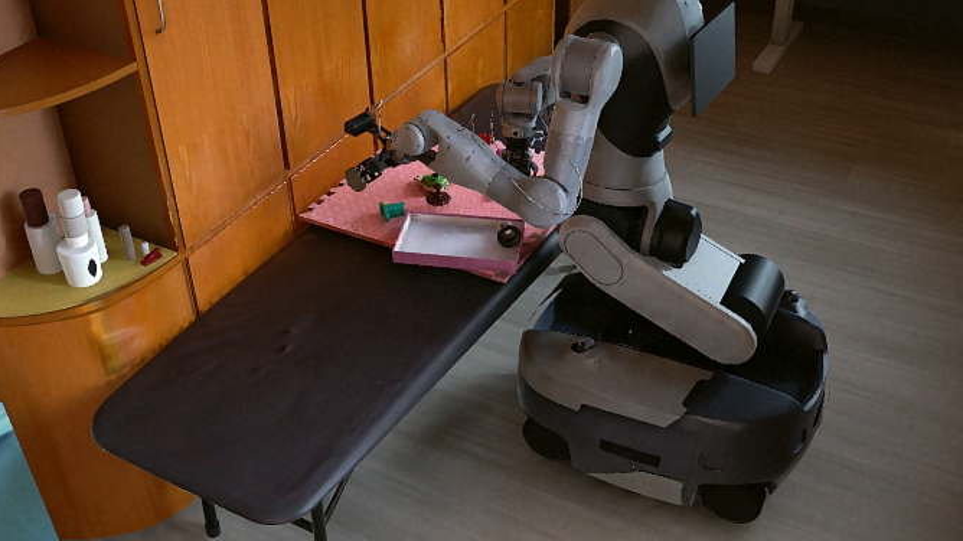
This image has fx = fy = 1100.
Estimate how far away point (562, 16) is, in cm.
391.5
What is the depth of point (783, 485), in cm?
272.4
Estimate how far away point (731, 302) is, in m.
2.506
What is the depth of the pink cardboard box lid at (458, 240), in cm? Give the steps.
Real size ≈ 30.1 cm
Endpoints: (398, 235), (520, 246)
Apparent size = √((520 - 398)² + (246 - 235)²) = 122 px
Distance from the camera = focal length × real size / apparent size = 1100 × 30.1 / 122 = 271.4 cm
